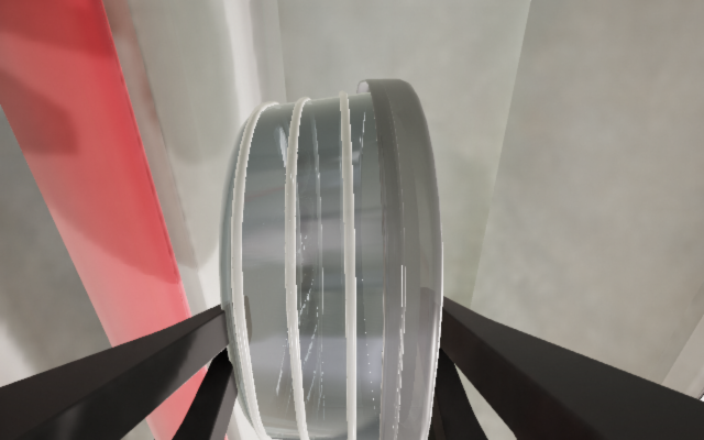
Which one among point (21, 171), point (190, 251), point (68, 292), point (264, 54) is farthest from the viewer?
point (68, 292)

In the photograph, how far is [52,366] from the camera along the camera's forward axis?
1.399 feet

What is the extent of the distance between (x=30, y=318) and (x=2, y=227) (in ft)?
0.369

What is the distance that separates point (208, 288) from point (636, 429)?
19.5 cm

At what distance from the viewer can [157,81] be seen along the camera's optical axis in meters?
0.144

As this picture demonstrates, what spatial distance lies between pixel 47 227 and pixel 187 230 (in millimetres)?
389

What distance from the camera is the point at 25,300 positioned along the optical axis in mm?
393

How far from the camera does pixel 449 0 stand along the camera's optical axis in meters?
0.381

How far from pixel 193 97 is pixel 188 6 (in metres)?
0.045

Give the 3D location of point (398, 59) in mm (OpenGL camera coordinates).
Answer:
(57, 194, -409)

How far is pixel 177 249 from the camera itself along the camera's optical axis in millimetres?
173

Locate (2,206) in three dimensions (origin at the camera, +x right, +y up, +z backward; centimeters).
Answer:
(-38.0, 1.5, -36.8)

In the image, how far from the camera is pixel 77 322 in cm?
46.6

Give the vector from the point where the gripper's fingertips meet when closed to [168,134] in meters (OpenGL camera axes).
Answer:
(-0.077, 0.067, -0.047)

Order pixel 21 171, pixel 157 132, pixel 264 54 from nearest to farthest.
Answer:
pixel 157 132 → pixel 264 54 → pixel 21 171

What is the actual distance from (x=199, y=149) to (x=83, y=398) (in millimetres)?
160

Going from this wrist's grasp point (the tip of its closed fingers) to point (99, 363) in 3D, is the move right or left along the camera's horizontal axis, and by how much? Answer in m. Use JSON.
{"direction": "left", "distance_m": 0.034}

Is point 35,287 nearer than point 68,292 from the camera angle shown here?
Yes

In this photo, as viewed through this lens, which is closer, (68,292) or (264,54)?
(264,54)

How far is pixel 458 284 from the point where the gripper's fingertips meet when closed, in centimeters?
49.1

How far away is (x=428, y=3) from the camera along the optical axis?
1.256 ft

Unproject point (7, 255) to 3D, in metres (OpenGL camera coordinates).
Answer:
(-0.380, -0.039, -0.372)

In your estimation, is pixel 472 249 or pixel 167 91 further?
pixel 472 249

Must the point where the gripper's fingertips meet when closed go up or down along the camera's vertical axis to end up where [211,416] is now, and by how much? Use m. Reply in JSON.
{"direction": "down", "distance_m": 0.019}

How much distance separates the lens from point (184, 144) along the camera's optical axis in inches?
6.56

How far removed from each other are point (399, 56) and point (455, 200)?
210 millimetres

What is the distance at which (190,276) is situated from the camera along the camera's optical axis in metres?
0.181
